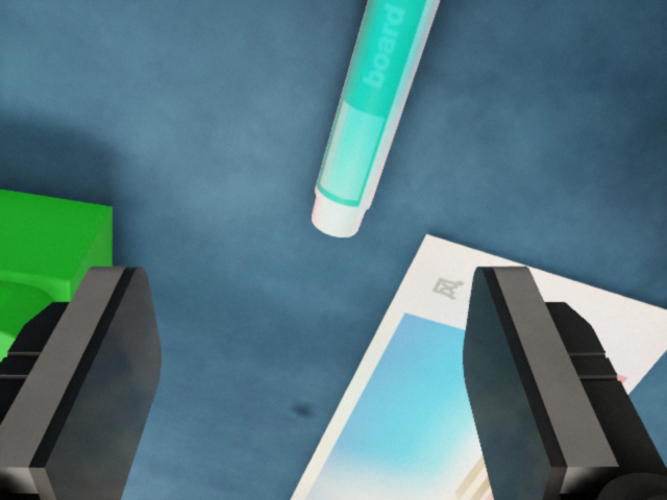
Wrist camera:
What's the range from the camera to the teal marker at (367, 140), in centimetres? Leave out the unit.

16.4

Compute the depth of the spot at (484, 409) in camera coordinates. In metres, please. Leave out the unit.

0.091

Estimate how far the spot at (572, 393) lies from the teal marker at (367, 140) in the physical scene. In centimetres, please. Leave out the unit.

10.3

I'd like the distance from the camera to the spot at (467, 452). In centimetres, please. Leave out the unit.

25.0

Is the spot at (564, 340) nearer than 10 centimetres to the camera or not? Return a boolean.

true

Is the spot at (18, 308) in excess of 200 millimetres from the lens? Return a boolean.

false

